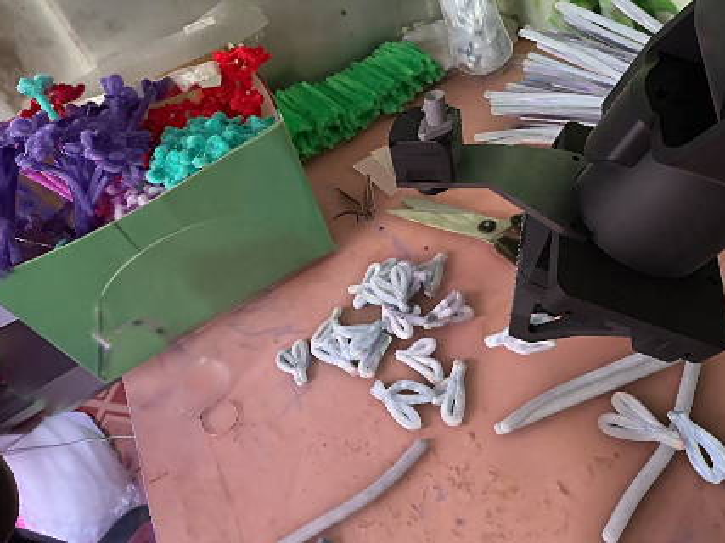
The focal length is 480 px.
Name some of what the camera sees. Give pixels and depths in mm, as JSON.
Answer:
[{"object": "cardboard box", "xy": [221, 257], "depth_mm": 388}, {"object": "short green craft stems", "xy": [335, 107], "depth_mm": 546}, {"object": "long white craft stem", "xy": [505, 133], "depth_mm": 473}]

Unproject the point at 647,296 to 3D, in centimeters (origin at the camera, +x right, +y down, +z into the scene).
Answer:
(10.3, 0.9, 17.9)

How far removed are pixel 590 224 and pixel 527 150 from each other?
0.138ft

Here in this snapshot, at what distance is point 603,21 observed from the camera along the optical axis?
1.521 ft

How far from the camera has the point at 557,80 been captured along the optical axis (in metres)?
0.497

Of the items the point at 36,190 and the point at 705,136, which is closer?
the point at 705,136

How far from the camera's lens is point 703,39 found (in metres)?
0.152

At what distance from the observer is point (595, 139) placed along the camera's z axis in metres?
0.178

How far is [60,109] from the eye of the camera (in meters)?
0.412

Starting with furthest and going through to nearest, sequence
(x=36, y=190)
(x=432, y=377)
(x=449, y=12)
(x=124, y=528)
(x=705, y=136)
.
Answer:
(x=124, y=528) → (x=449, y=12) → (x=36, y=190) → (x=432, y=377) → (x=705, y=136)

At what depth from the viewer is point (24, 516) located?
79.3cm

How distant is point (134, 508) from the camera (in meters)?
0.770

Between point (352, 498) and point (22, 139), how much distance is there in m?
0.336

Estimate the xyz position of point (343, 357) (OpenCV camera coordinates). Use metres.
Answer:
(-0.014, 0.064, 0.359)

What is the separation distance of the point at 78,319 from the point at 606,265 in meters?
0.361

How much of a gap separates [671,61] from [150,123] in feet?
1.236

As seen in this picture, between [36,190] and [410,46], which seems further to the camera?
[410,46]

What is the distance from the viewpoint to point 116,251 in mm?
339
